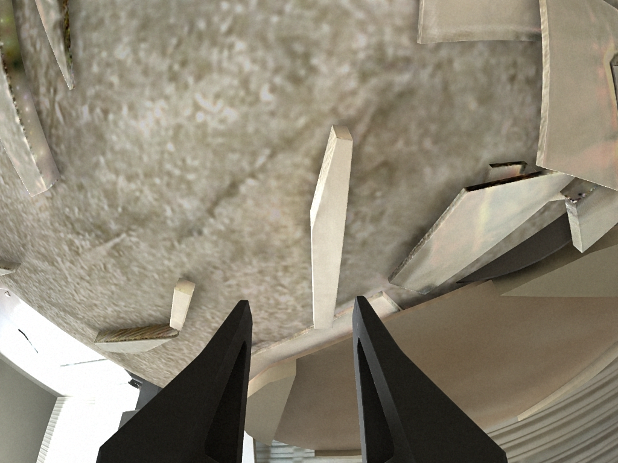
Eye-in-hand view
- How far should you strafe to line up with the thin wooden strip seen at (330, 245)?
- 1.2 cm right.
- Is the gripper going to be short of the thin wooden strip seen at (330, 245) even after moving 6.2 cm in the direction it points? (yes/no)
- No.
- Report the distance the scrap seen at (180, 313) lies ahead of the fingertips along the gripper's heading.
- 3.7 cm.
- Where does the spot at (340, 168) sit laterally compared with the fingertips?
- 1.5 cm right.
